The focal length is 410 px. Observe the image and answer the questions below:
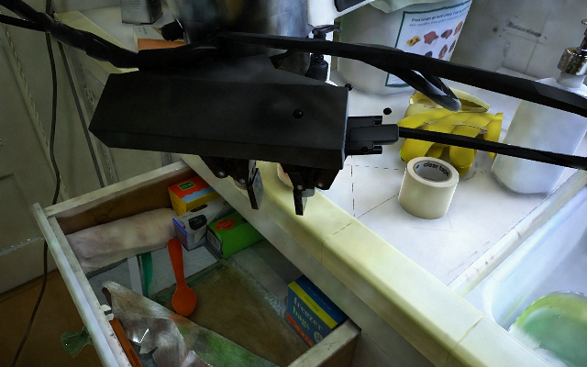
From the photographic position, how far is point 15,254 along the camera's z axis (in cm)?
137.4

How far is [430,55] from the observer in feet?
2.290

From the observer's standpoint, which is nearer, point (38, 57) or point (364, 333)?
point (364, 333)

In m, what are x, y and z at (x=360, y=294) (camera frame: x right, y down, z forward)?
(0.068, 0.112, 0.412)

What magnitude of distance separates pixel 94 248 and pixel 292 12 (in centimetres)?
53.0

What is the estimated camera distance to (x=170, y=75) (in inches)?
8.67

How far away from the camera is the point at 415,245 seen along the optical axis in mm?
431

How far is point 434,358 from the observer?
359 mm

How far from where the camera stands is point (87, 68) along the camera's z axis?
1.005 meters

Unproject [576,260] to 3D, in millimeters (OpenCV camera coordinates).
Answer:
(463, 125, 668)

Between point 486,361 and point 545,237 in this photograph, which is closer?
point 486,361

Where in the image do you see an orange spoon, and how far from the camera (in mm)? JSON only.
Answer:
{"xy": [187, 298], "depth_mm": 577}

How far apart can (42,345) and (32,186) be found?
0.498m

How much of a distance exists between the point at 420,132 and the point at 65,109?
3.833ft

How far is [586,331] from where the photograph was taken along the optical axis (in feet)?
1.718

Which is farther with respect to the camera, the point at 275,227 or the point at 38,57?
the point at 38,57

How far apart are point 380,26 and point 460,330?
463mm

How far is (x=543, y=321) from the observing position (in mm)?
533

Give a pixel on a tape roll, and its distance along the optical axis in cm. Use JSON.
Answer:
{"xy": [436, 188], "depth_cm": 43.7}

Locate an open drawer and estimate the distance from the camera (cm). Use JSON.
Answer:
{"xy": [122, 199], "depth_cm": 66.6}
